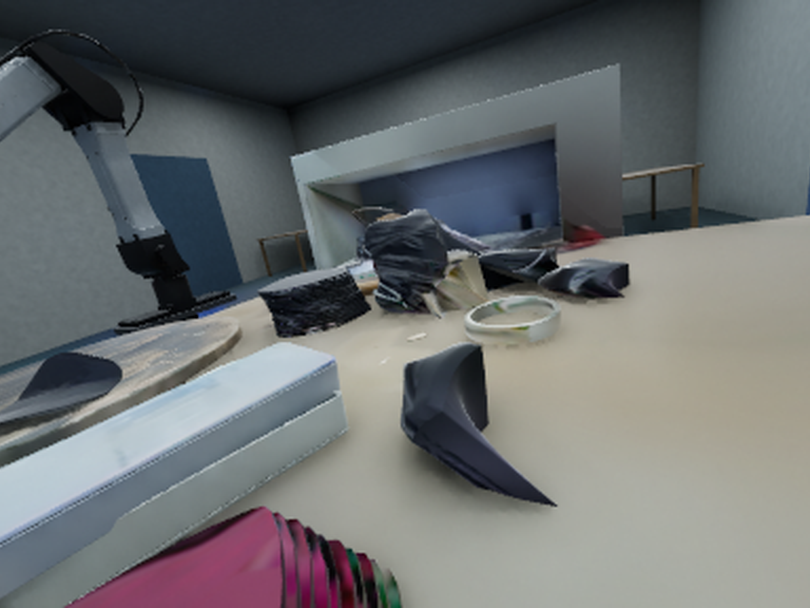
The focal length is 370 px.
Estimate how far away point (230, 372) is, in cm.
22.4
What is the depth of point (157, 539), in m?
0.16
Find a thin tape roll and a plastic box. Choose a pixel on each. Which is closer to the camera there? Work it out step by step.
Thin tape roll: pixel (524, 305), depth ≈ 36.6 cm
Plastic box: pixel (205, 457), depth ≈ 16.7 cm
Depths: 16.7 < 36.6
Closer to the camera: plastic box
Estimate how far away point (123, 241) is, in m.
0.67
